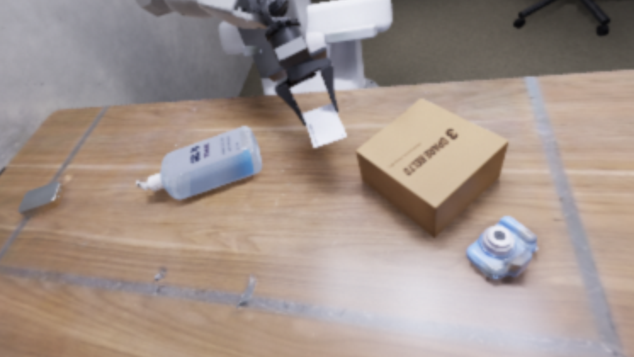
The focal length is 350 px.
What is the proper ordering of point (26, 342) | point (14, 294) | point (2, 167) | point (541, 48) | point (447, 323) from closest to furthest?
1. point (447, 323)
2. point (26, 342)
3. point (14, 294)
4. point (2, 167)
5. point (541, 48)

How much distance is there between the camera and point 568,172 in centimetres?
57.8

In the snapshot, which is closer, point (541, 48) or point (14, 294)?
point (14, 294)

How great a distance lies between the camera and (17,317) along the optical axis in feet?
2.03

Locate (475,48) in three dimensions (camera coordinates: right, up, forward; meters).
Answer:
(0.876, 0.755, 2.040)

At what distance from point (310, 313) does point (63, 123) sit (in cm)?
92.0

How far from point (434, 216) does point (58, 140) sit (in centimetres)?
98.1

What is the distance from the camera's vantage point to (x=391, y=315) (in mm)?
512

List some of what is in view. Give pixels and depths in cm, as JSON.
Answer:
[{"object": "white card", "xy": [320, 131], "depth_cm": 56.6}, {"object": "cardboard box", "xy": [418, 165], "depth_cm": 52.9}, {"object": "small gray box", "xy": [36, 199], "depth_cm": 75.5}, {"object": "soap dispenser", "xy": [196, 177], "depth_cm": 64.4}]

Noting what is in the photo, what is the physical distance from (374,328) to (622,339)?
0.27 metres

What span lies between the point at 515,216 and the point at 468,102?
9.48 inches

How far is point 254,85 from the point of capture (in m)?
2.28

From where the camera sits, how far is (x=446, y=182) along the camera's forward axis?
50.4cm

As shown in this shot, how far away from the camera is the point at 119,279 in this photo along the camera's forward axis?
2.042 ft

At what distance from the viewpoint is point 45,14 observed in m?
0.96

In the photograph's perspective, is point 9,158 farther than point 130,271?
Yes

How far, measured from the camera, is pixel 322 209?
62.3 centimetres

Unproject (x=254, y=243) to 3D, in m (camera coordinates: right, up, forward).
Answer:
(-0.113, -0.106, 0.611)
